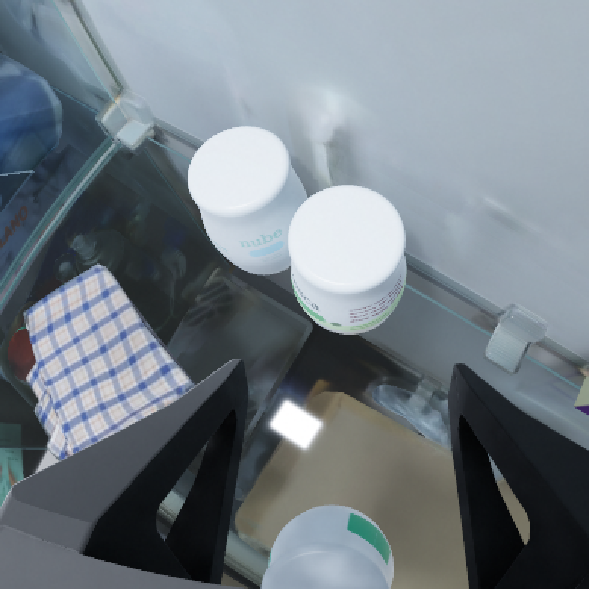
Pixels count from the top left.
Q1. From the camera, how far is the point at (232, 130)?
(a) 187mm (b) 98mm (c) 358mm
A1. (a) 187mm

Q2. Given the point at (223, 424) and the white roll-on bottle near (347, 227), return the one farther from the camera.
(a) the point at (223, 424) (b) the white roll-on bottle near (347, 227)
A2. (b) the white roll-on bottle near (347, 227)

Q3. Range to the point at (91, 350)?
(a) 75mm (b) 248mm (c) 136mm (d) 41mm
A3. (b) 248mm

Q4. the point at (64, 318) further from lens than the point at (353, 259)
(a) No (b) Yes
A4. (b) Yes

Q5. If I'm looking through this camera, how far away is the point at (77, 368)?
(a) 246mm (b) 387mm (c) 609mm
A5. (a) 246mm

Q6. Estimate the distance from the camera to the point at (77, 442).
(a) 233mm (b) 161mm (c) 111mm
A6. (a) 233mm

